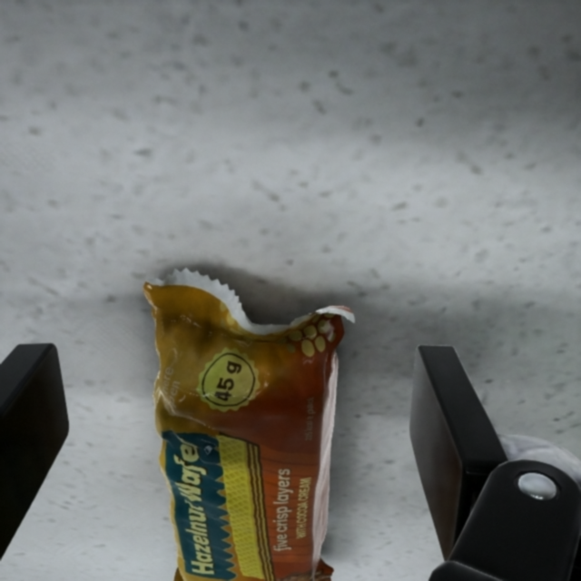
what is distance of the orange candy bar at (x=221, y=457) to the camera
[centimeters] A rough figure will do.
It's roughly 15 cm from the lens.
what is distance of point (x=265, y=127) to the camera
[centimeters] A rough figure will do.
It's roughly 12 cm from the lens.
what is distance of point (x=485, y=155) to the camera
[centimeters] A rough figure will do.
It's roughly 13 cm from the lens.
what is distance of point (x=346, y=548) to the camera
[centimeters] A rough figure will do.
It's roughly 22 cm from the lens.
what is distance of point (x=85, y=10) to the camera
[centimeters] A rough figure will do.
It's roughly 11 cm from the lens.
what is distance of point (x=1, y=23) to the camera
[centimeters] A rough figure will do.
It's roughly 11 cm from the lens.
